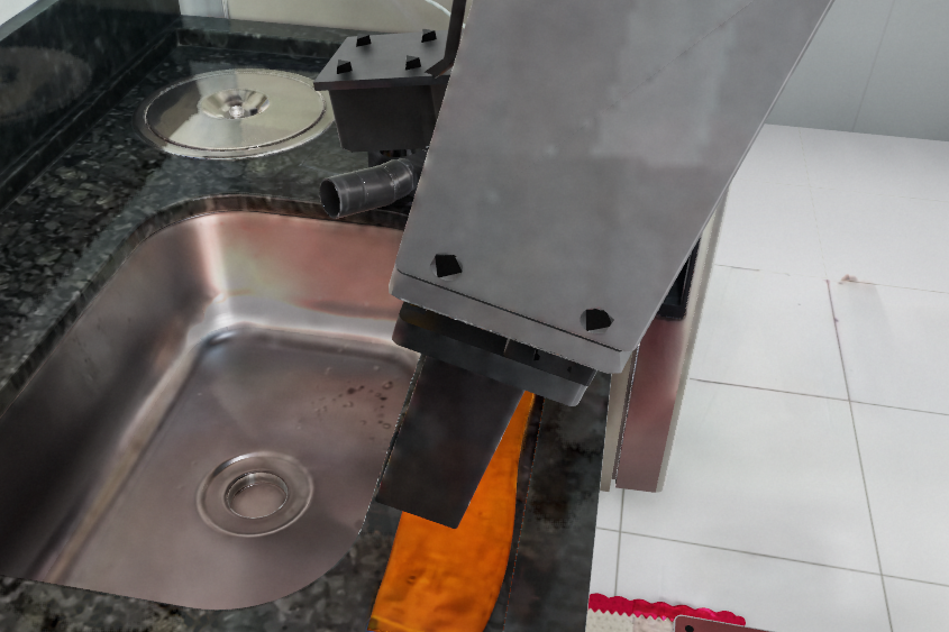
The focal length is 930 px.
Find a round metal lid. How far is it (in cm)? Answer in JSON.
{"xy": [281, 116], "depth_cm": 106.0}
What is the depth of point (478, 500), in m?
0.636
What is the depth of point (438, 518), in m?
0.240
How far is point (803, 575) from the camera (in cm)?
173.4
